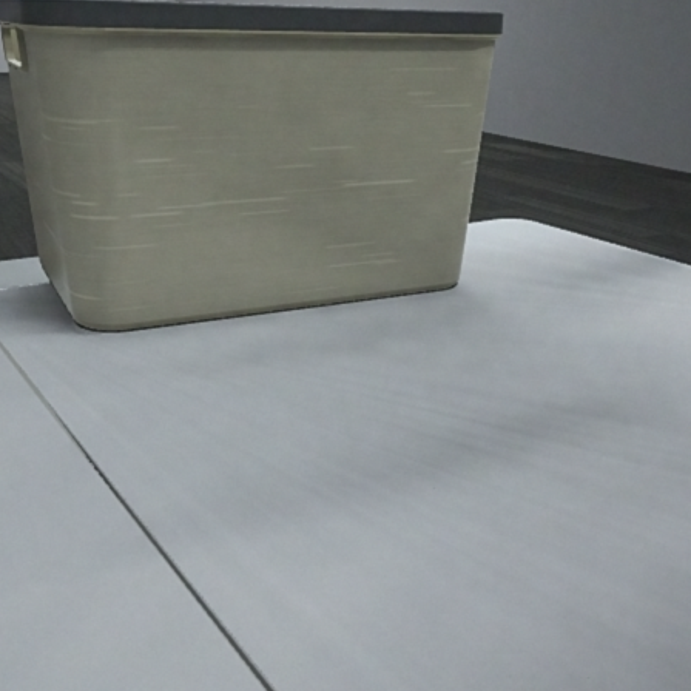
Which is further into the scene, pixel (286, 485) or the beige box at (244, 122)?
The beige box at (244, 122).
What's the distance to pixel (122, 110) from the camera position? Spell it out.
Fifty-three centimetres.
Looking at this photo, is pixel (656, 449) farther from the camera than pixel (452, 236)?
No.
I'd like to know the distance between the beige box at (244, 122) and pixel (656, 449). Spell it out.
Thirty-three centimetres.
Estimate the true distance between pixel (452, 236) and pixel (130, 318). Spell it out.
Twenty-six centimetres.
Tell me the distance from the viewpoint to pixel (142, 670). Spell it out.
Twenty-nine centimetres.
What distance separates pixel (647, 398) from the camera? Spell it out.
Fifty-two centimetres.
